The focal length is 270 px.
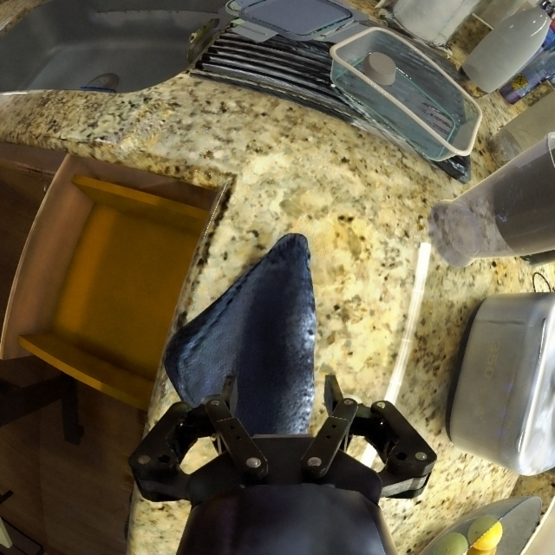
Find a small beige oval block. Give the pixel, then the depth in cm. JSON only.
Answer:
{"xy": [378, 63], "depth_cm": 28.2}

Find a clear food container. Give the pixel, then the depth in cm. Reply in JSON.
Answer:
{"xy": [413, 71], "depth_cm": 29.4}

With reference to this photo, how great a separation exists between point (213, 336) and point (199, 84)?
0.299 metres

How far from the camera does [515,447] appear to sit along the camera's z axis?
0.144 m

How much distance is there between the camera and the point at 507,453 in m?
0.151

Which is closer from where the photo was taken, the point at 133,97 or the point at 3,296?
the point at 133,97

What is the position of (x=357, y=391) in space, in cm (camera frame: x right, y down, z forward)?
(8.1, 11.6, 25.4)

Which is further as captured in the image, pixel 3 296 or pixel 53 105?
pixel 3 296

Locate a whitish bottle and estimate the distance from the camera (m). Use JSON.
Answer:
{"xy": [478, 70], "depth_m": 0.300}

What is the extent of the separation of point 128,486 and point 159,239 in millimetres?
1330

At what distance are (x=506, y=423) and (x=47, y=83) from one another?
1.209m

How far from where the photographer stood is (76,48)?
0.494m

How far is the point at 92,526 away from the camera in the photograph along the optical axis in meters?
0.834

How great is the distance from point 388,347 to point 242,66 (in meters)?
0.381

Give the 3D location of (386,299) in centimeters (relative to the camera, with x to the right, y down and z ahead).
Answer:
(11.4, 2.3, 27.1)

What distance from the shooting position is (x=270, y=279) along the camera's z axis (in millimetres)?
233

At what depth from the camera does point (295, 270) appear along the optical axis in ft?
0.729

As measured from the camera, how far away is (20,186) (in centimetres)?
63.5

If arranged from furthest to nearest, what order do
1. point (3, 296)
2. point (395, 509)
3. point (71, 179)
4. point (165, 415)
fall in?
point (3, 296) > point (71, 179) > point (395, 509) > point (165, 415)

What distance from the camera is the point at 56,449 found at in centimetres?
89.2
